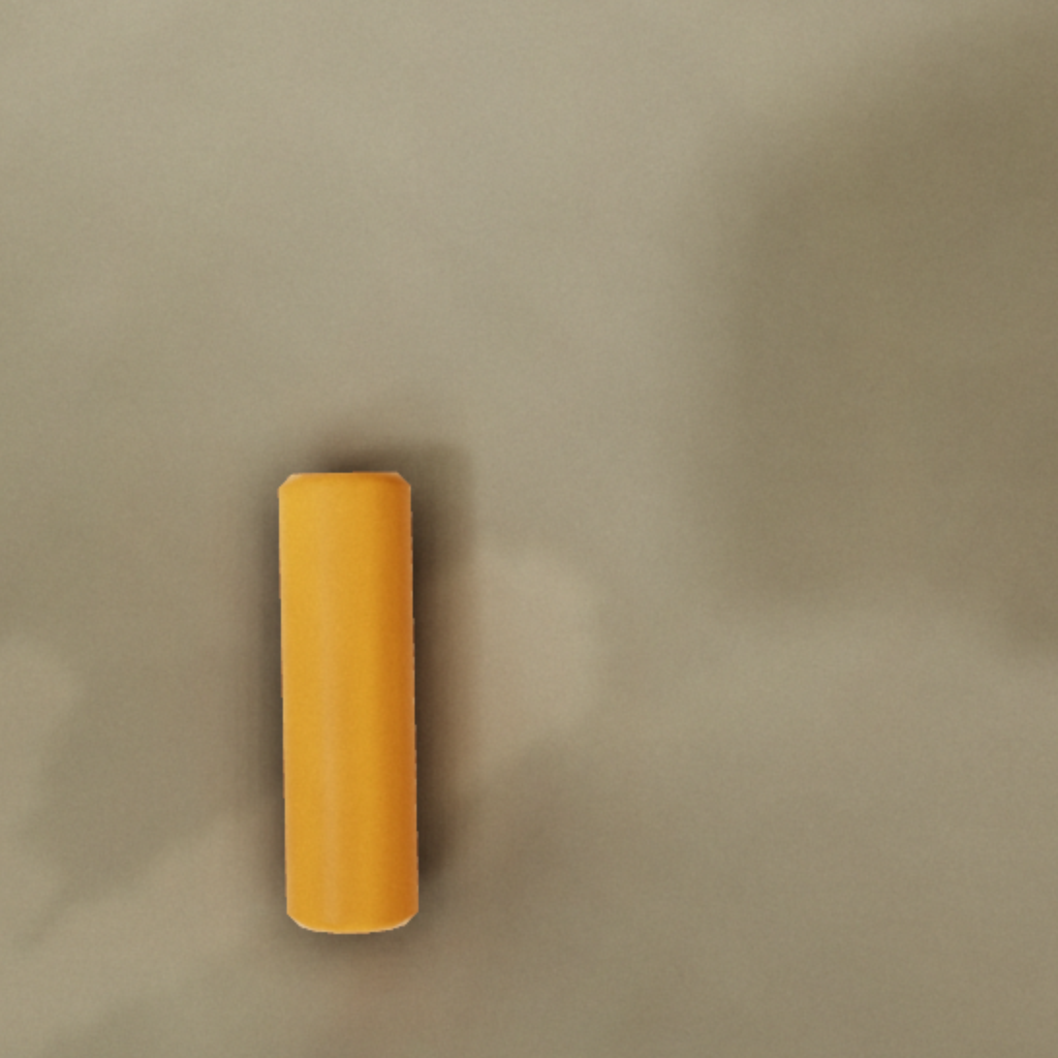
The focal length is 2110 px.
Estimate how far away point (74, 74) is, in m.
0.209
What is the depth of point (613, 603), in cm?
21.0
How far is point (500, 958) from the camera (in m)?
0.210
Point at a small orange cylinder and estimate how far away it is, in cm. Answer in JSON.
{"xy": [359, 522], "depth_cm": 19.7}
